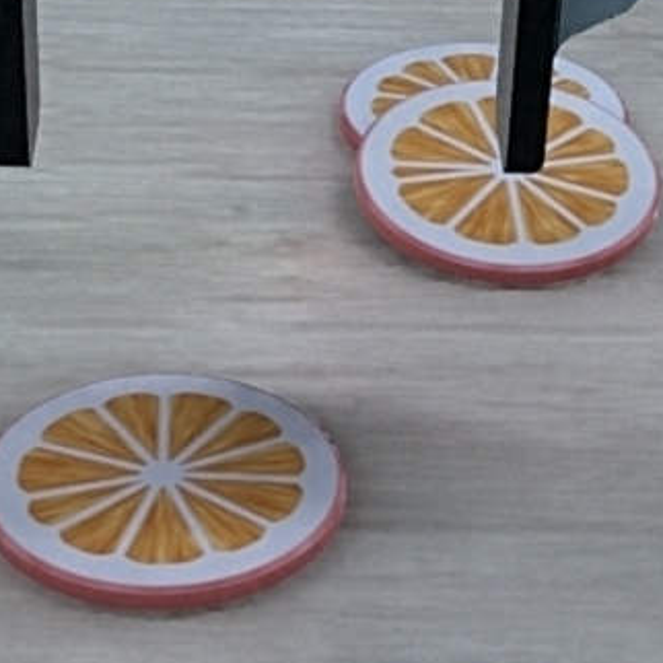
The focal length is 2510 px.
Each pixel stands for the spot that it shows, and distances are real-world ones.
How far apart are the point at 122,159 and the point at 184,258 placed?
0.039m

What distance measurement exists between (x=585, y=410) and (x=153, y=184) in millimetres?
107

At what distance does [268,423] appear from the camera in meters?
0.412

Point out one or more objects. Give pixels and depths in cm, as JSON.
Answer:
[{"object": "orange slice", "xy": [441, 138], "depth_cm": 48.3}]

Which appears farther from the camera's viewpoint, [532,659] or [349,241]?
[349,241]

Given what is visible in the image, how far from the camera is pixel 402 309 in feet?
1.479

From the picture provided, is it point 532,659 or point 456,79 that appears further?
point 456,79

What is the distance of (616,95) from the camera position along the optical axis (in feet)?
1.677

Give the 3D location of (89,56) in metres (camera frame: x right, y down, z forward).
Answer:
(-0.051, -0.058, 0.530)

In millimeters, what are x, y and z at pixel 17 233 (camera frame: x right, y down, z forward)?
(-58, -18, 469)

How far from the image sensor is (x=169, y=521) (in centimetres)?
39.0

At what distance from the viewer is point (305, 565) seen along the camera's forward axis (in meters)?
0.388

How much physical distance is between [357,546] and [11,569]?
54 mm

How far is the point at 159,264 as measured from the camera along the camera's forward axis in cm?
46.2

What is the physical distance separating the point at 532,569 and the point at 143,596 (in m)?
0.061

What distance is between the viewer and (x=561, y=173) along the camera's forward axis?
18.75 inches

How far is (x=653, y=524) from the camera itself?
40.0 cm
